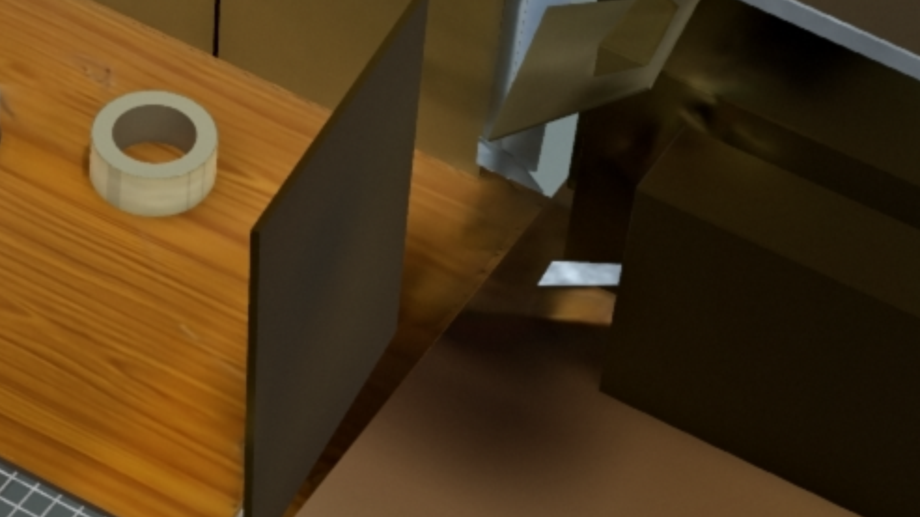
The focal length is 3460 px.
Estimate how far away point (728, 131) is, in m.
2.867
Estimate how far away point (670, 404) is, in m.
2.937
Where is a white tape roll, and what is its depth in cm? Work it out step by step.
Position in the image: (109, 167)
Endpoints: (91, 149), (216, 156)
Size in pixels = sqrt((216 - 91)**2 + (156 - 149)**2) = 125 px
True size ~ 11.1 cm
Distance = focal length * true size / size in pixels = 3460 * 11.1 / 125 = 307.2 cm
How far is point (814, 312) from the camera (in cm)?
277.9
